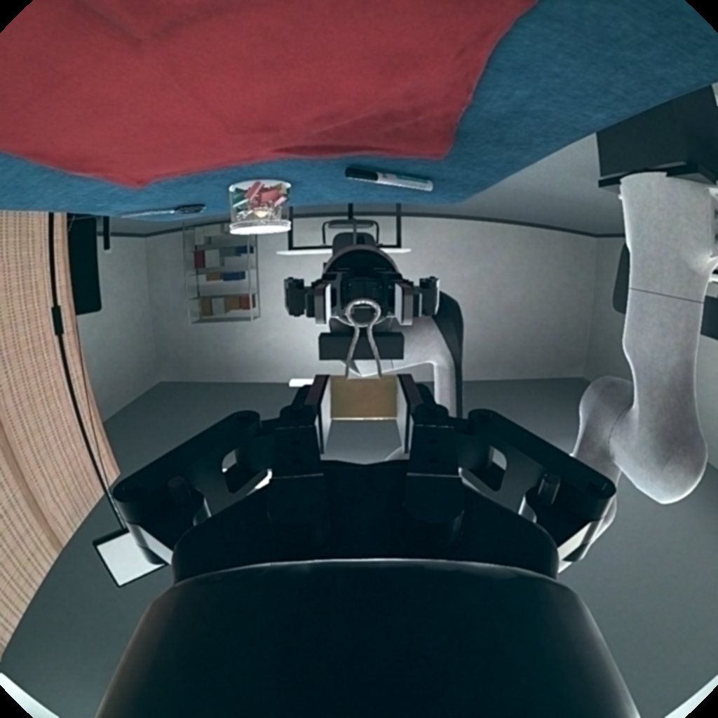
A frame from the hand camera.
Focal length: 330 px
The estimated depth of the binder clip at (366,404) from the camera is 15.6 centimeters.
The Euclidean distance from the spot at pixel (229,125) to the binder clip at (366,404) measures 25.5 centimeters.
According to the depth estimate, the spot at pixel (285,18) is 9.9 centimeters from the camera.
